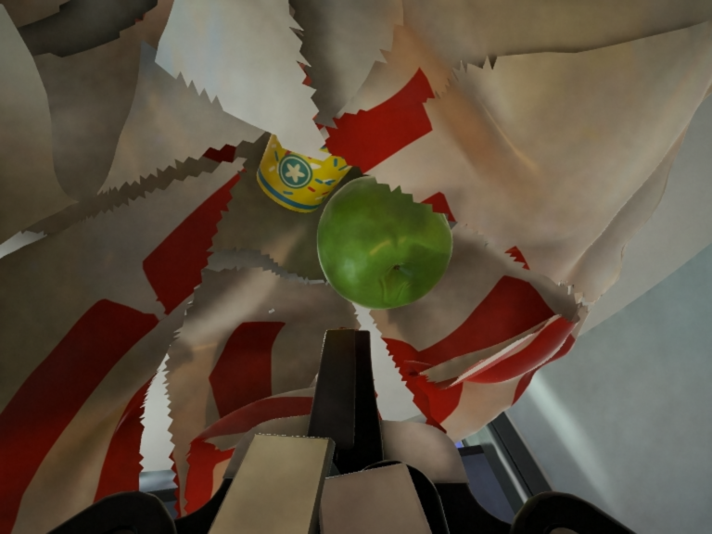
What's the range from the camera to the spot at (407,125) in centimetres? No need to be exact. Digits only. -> 11
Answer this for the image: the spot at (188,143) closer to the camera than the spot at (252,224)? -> yes
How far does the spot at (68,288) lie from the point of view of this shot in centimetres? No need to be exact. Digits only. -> 12
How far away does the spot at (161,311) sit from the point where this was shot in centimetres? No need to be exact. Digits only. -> 14
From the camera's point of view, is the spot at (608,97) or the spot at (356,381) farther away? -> spot at (608,97)
